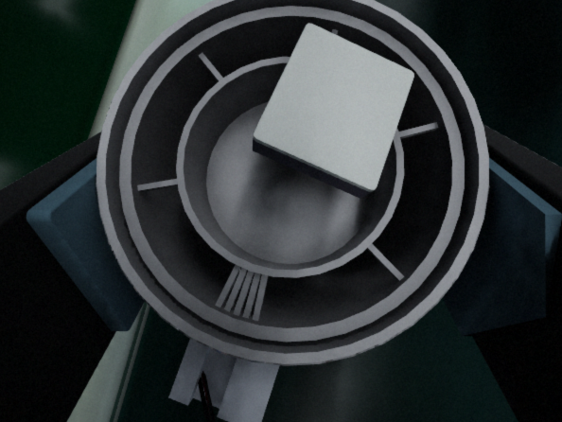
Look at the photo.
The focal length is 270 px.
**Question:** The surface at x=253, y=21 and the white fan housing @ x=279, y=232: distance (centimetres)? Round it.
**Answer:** roughly 4 cm

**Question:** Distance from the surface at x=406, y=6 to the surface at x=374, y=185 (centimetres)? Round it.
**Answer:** ~15 cm

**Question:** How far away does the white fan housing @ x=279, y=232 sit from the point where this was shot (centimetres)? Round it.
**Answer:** It's roughly 6 cm from the lens.

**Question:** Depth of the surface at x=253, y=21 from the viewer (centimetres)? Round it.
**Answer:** The depth is 5 cm.

